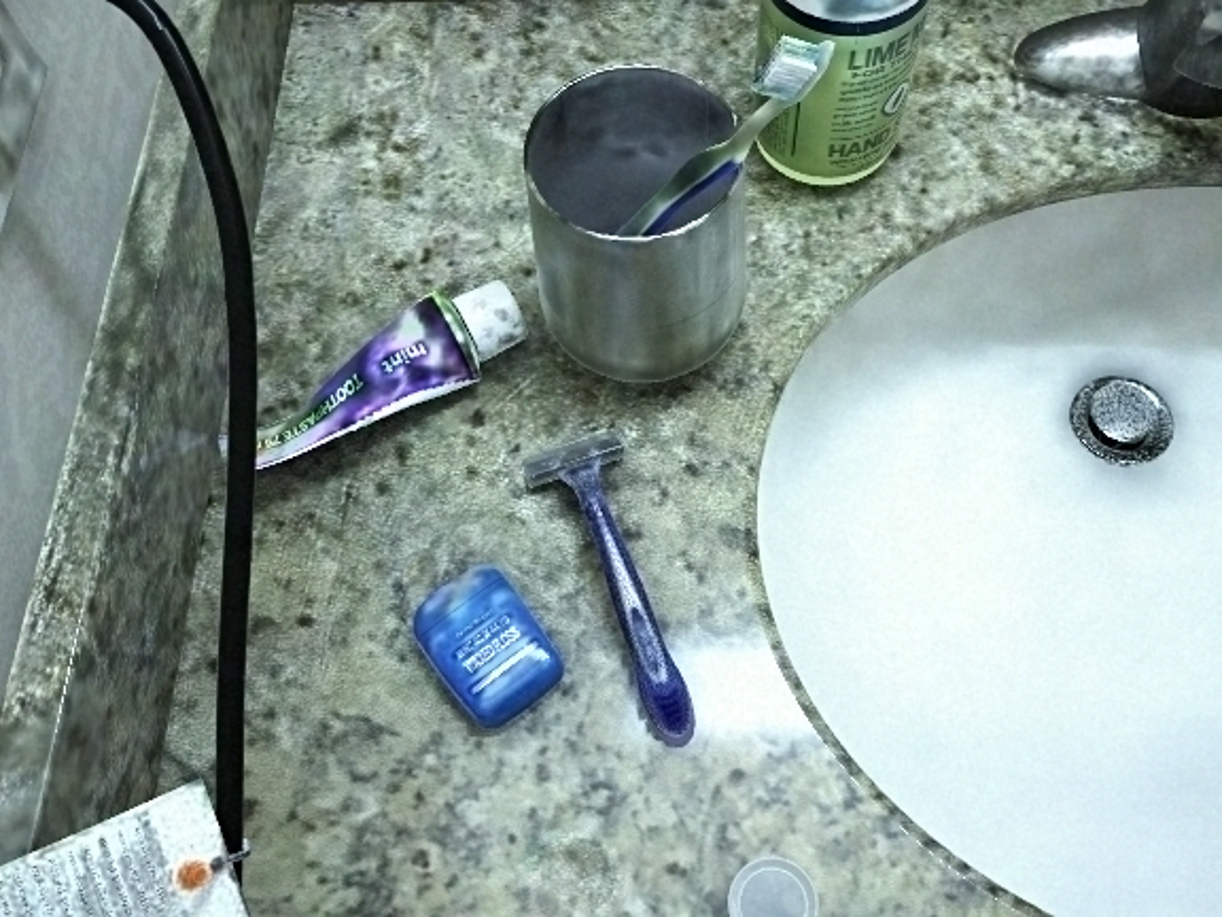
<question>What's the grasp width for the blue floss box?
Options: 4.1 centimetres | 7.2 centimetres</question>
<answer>4.1 centimetres</answer>
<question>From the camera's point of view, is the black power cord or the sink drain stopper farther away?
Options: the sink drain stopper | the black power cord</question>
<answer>the sink drain stopper</answer>
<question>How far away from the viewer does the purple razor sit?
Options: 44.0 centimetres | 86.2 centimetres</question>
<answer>44.0 centimetres</answer>
